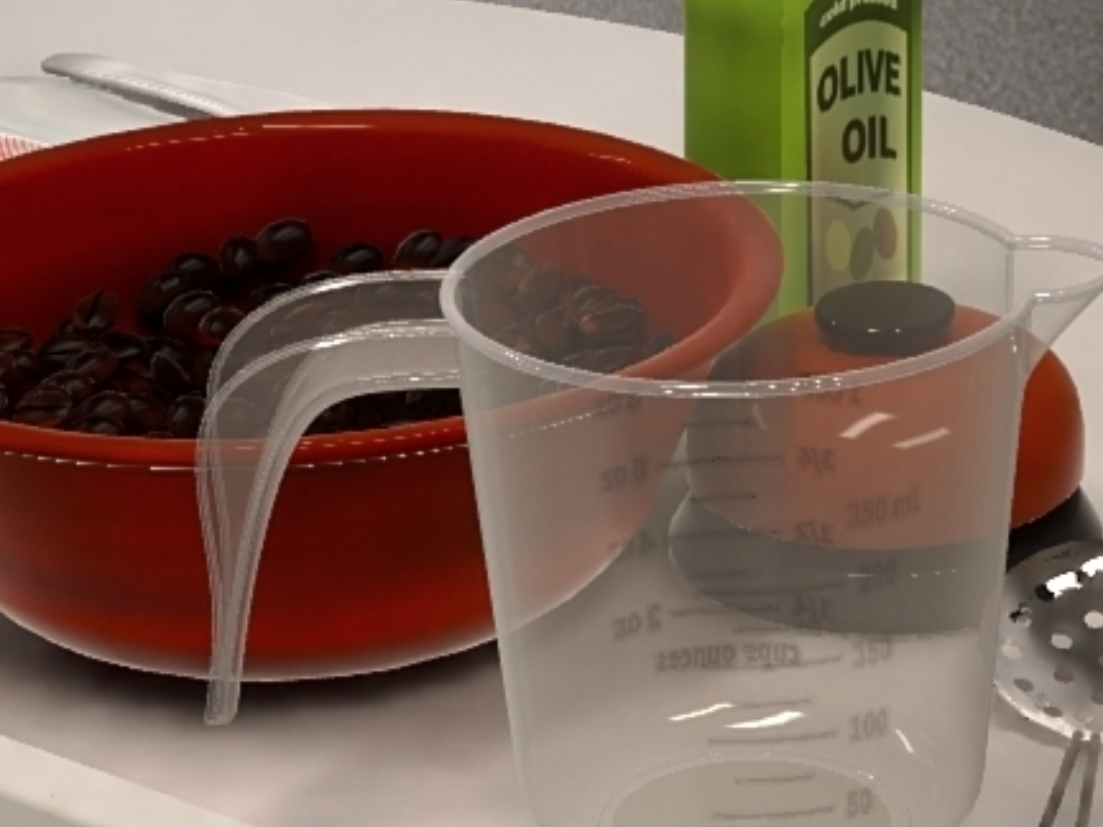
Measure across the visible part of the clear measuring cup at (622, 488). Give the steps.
True span: about 9.7 cm
Endpoints: (528, 809), (712, 181)
Apparent span = sqrt((712 - 528)^2 + (809 - 181)^2) = 654 px
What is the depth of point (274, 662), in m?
0.65
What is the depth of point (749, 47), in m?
0.72
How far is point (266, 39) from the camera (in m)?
0.98
